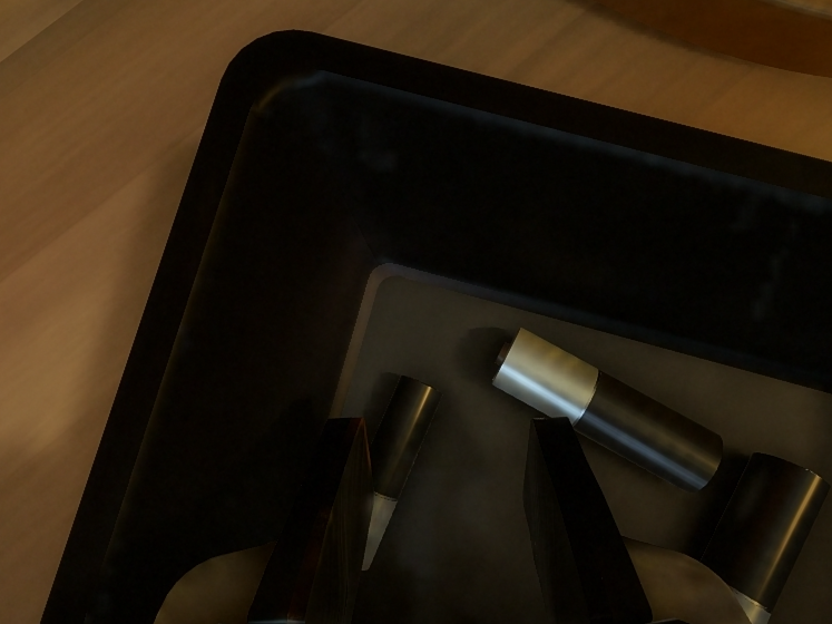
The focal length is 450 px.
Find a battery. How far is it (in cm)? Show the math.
Position in the image: (645, 440)
Edges: (500, 352), (715, 470)
Apparent span = sqrt((715 - 500)^2 + (470 - 352)^2) = 245 px
Real span: about 5.0 cm
Depth = focal length * real span / apparent span = 450 * 5.0 / 245 = 9.2 cm
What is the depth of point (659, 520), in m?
0.104
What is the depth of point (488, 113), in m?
0.065
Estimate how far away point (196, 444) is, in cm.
6.9
